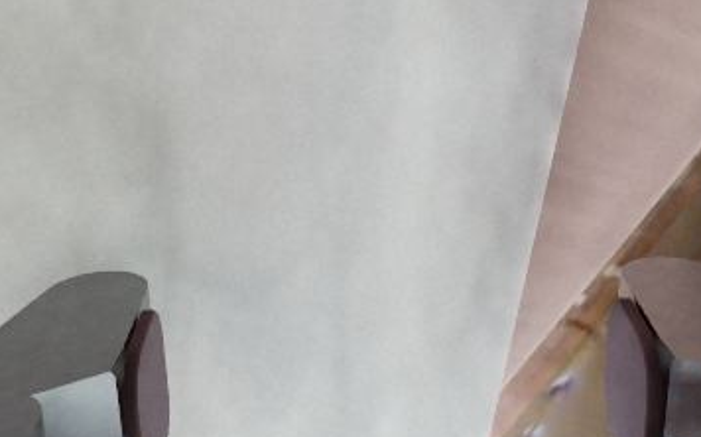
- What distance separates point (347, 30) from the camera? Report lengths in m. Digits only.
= 0.136
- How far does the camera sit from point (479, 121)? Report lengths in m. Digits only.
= 0.146
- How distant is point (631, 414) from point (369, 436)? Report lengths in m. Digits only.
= 0.067
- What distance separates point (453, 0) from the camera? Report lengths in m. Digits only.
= 0.130
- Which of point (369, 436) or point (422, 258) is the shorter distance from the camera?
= point (422, 258)
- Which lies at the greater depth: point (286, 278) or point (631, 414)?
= point (286, 278)
